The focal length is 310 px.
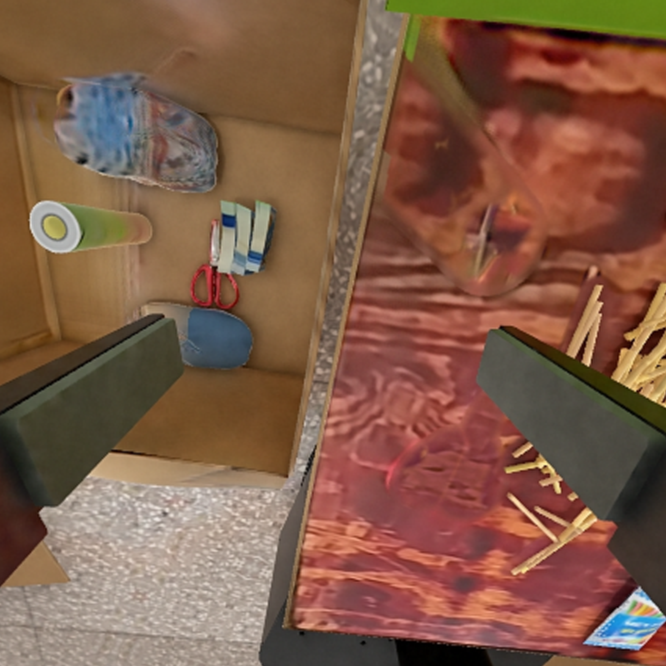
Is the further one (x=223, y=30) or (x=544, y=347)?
(x=223, y=30)

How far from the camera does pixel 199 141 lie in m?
0.47

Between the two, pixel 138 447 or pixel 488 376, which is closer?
pixel 488 376

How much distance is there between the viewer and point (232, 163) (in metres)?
0.53

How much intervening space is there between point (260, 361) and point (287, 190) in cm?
31.5

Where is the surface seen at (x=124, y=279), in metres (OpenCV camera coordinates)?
(-0.385, -0.094, 0.568)

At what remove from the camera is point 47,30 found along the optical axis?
13.75 inches

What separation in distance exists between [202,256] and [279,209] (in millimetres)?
162

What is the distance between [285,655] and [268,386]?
57.9cm

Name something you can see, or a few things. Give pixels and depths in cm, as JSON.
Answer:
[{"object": "green orange cylinder", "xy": [49, 231], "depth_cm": 37.8}]

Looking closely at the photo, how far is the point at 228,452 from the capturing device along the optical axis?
1.176ft

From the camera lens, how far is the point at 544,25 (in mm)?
175

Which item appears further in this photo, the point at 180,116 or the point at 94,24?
the point at 180,116

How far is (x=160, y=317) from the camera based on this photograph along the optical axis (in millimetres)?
84

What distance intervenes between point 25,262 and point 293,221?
0.46m

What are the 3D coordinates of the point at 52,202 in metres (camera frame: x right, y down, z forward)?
(-0.328, -0.149, 0.365)

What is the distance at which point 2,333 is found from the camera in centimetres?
48.2

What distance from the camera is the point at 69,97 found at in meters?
0.44
